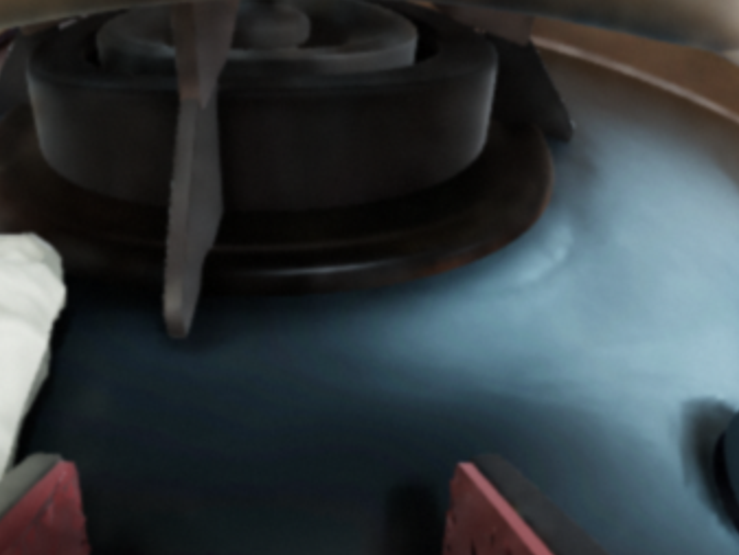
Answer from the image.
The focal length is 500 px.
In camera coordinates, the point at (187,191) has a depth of 9.6 cm.
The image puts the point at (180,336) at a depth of 10.1 cm.
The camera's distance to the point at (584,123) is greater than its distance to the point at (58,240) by 12.5 cm.
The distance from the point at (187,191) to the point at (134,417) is 4.6 cm.
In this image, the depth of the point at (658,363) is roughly 12.0 cm.
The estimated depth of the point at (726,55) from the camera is 40.5 cm.
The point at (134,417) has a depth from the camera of 8.6 cm.
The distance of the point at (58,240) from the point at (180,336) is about 4.9 cm.
